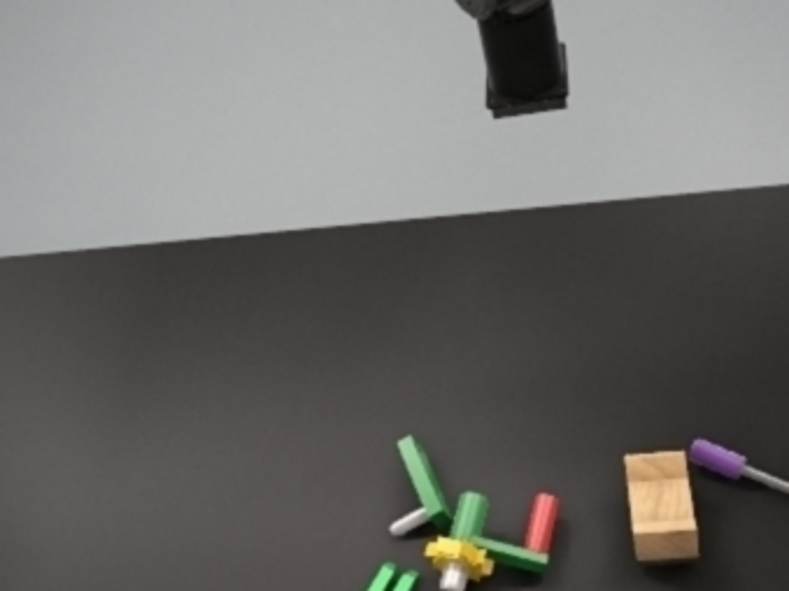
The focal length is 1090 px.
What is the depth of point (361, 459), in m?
0.767
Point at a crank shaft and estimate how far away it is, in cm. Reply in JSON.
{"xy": [445, 554], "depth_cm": 65.8}
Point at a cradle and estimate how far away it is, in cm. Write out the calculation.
Position in the image: (673, 543)
Edges: (656, 454), (668, 562)
Size in pixels = √((668 − 656)² + (562 − 454)²) = 109 px
True size ≈ 6.5 cm
Depth = focal length × true size ÷ size in pixels = 1090 × 6.5 ÷ 109 = 65.0 cm
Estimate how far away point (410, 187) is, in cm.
217.3
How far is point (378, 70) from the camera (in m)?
2.496
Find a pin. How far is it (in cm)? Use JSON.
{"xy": [706, 454], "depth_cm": 68.6}
